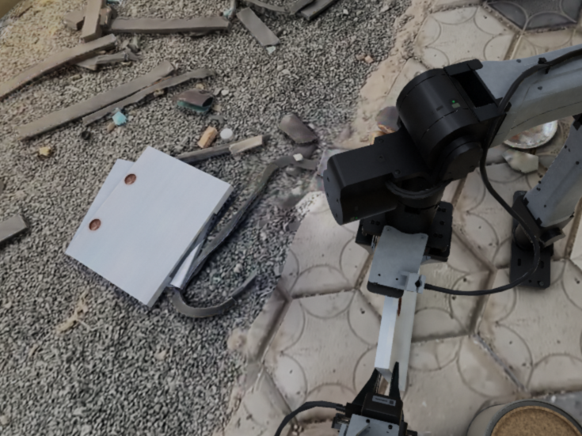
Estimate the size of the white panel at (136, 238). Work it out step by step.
True size ≈ 30.2 cm
Opposite edges: (108, 280), (188, 164)
Size in pixels = sqrt((188 - 108)^2 + (280 - 164)^2) = 141 px
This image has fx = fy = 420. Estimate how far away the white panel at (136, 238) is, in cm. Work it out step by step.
Depth = focal length * true size / size in pixels = 420 * 30.2 / 141 = 90.0 cm
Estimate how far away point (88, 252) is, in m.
0.907
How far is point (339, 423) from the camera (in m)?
0.502
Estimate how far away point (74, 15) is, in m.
1.247
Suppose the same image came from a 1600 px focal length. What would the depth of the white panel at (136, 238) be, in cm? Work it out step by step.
Depth = focal length * true size / size in pixels = 1600 * 30.2 / 141 = 342.7 cm
